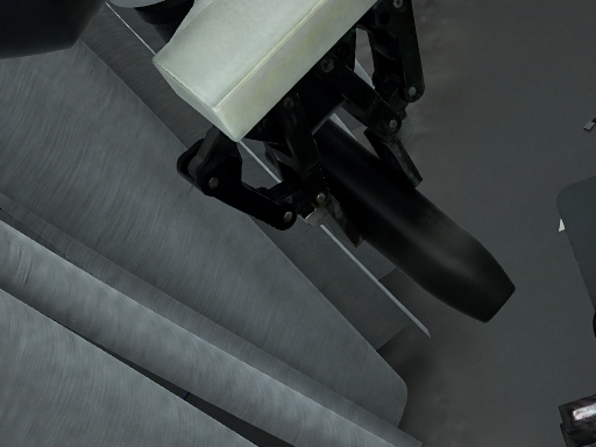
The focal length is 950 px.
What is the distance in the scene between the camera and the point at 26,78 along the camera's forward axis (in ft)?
2.674

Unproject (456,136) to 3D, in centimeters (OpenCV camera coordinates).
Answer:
(32.4, -17.7, 193.2)

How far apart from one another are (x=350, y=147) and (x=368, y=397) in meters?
1.008

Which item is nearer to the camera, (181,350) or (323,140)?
(323,140)

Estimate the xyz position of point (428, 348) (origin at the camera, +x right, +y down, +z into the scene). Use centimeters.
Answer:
(23.0, 22.0, 166.4)

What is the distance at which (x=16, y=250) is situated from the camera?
2.126 feet

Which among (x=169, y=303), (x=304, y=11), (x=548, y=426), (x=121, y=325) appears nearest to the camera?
(x=304, y=11)

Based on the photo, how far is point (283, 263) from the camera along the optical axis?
3.937 ft

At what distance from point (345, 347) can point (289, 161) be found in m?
0.938

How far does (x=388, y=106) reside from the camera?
1.524ft

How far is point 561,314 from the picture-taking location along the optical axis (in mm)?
1592

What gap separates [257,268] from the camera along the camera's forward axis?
1.149m

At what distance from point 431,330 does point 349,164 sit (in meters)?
1.230

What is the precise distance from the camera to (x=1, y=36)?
231mm

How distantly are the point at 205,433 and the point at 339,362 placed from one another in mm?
607

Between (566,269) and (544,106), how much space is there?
394mm

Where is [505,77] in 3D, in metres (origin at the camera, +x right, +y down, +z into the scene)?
(0.433, -0.304, 1.971)

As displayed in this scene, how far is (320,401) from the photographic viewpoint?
124.9cm

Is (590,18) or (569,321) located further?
(590,18)

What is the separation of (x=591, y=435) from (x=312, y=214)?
0.213m

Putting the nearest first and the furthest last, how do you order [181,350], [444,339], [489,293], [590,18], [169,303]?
[489,293], [181,350], [169,303], [444,339], [590,18]

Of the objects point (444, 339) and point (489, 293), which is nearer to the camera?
point (489, 293)

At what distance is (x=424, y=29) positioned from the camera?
7.119 feet
